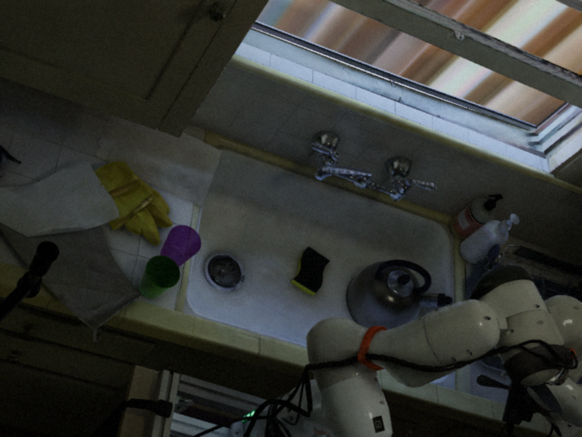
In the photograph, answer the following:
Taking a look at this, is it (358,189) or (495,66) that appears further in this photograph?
(358,189)

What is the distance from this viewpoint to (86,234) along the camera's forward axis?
2.111 meters

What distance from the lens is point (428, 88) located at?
2.473m

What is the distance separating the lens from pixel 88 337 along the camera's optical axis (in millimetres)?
2160

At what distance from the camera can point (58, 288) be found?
2.009 meters

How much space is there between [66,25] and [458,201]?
4.126 ft

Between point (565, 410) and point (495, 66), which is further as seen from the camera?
point (495, 66)

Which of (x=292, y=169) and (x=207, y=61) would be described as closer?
(x=207, y=61)

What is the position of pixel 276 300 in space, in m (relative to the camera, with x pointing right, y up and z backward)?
(-0.038, -0.210, -2.492)

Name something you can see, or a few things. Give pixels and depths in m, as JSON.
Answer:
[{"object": "faucet", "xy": [395, 198], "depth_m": 2.414}, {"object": "paper towel", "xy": [62, 211], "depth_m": 2.092}, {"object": "steel kettle", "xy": [381, 304], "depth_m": 2.486}, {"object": "yellow rubber gloves", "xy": [125, 183], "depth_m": 2.157}, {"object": "sponge", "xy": [314, 262], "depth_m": 2.567}, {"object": "window sash", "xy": [418, 17], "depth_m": 2.126}]

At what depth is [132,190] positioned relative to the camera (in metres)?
2.178

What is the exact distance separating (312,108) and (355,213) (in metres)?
0.398

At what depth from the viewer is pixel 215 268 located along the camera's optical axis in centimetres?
248.1

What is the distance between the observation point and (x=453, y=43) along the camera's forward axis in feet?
7.166

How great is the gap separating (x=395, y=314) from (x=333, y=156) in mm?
463

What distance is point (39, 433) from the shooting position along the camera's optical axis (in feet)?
9.231

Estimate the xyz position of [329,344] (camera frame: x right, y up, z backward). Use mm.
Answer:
(69, -228, -1757)

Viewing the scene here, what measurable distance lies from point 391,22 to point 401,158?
1.358 feet
